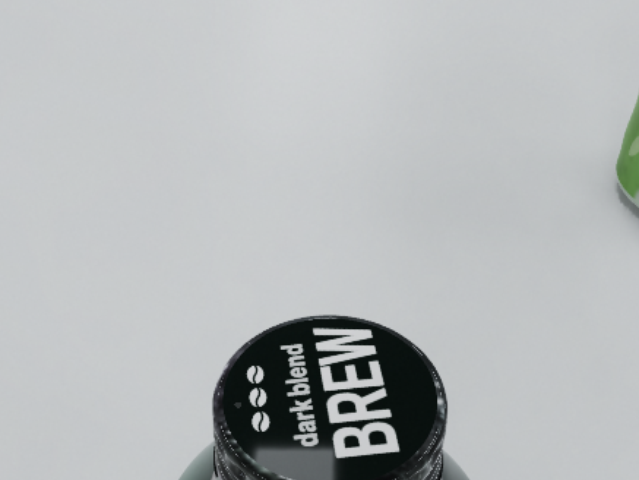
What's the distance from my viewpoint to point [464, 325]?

Close to 13.1 inches.

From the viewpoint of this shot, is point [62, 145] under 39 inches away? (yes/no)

yes

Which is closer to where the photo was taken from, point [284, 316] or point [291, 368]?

Point [291, 368] is nearer.

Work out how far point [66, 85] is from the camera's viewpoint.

That's 17.9 inches.

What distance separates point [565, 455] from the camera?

That's 11.3 inches.

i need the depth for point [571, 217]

Estimated at 14.9 inches.

